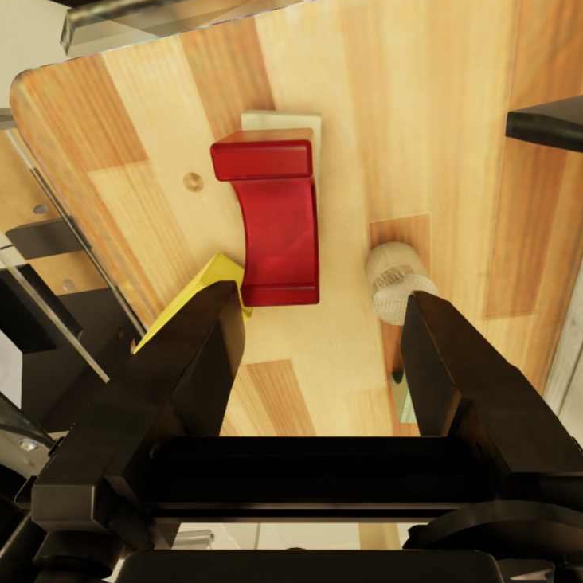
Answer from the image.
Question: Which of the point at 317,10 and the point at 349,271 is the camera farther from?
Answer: the point at 349,271

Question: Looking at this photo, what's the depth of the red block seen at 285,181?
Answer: about 93 mm

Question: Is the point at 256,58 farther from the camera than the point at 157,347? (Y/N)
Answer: Y

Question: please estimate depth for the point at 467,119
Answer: about 101 mm

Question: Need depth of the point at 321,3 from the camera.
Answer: about 85 mm

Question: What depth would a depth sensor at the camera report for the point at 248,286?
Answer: about 109 mm

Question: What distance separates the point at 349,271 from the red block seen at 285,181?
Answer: about 72 mm

